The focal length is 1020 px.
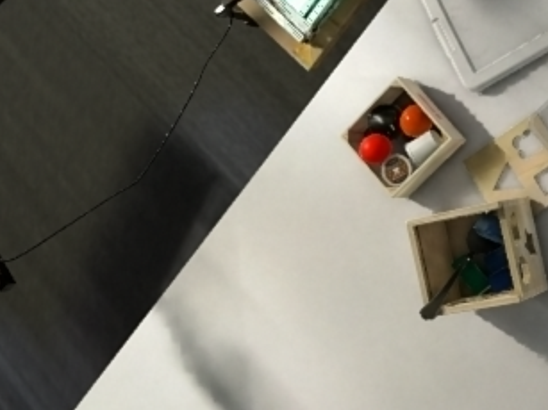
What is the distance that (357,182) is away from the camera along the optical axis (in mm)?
1637

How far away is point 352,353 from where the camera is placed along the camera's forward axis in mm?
1649

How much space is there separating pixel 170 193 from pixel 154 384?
1325 mm

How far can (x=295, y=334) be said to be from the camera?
170.1 centimetres

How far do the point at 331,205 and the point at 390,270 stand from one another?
145 millimetres

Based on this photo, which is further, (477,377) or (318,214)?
(318,214)

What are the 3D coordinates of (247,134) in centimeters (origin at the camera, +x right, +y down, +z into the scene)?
(-7.8, -20.5, 297.9)

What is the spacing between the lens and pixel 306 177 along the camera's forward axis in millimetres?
1684

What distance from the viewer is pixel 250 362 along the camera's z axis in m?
1.746

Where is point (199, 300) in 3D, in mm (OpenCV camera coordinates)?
(-132, 168, 1797)

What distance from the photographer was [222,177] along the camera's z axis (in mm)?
3027

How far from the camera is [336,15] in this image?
1.790 metres

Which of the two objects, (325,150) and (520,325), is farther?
(325,150)

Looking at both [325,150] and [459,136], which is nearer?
[459,136]

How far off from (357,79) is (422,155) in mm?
187

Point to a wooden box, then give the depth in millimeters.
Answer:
(350, 136), 1585 millimeters

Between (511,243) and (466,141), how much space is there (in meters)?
0.222

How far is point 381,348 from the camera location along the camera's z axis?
162.3cm
